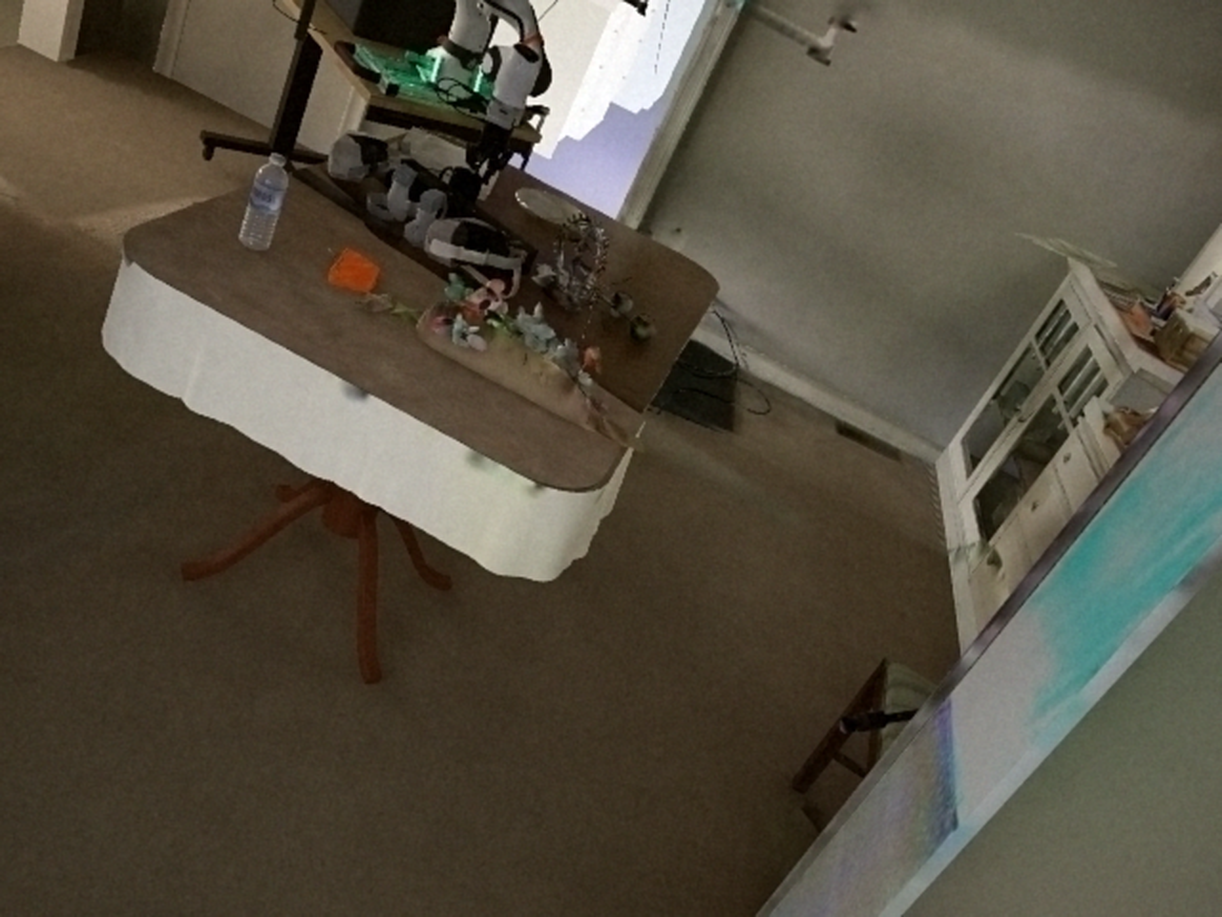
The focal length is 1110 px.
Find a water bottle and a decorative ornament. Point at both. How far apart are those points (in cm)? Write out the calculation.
Water bottle: at (252, 228), depth ≈ 220.8 cm
Decorative ornament: at (554, 289), depth ≈ 265.0 cm
Difference across the image ≈ 57.8 cm
Depth difference = 265.0 − 220.8 = 44.2 cm
Distance = √(difference across the image² + depth difference²) = √(57.8² + 44.2²) = 72.8 cm
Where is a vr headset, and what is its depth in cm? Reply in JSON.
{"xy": [442, 245], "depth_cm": 249.8}
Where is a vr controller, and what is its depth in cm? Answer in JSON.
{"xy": [396, 207], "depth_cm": 262.6}
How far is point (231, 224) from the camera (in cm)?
228.6
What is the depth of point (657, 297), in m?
2.966
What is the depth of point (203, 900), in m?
1.947
